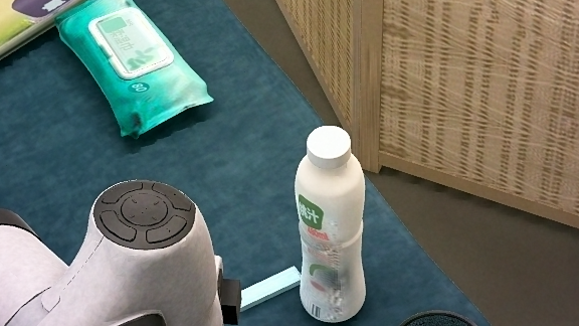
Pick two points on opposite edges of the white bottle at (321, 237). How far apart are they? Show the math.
Real size ~ 5.8 cm
Opposite edges: (300, 237), (361, 237)
Size in the image = 361 - 300 = 61 px
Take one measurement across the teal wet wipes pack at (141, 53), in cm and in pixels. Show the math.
Real size ~ 9.4 cm
Opposite edges: (96, 82), (166, 38)
Size in the image = sqrt((166 - 96)**2 + (82 - 38)**2) = 83 px
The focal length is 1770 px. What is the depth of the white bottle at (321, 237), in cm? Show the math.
Distance from the camera = focal length * real size / size in the image = 1770 * 5.8 / 61 = 168.3 cm
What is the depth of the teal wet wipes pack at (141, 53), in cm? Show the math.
Distance from the camera = focal length * real size / size in the image = 1770 * 9.4 / 83 = 200.5 cm
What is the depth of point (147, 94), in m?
1.899
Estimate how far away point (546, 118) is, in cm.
258.6
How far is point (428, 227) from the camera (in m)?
2.766
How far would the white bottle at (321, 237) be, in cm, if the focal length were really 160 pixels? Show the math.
Distance from the camera = focal length * real size / size in the image = 160 * 5.8 / 61 = 15.2 cm
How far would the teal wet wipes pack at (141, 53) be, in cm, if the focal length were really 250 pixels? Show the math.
Distance from the camera = focal length * real size / size in the image = 250 * 9.4 / 83 = 28.3 cm
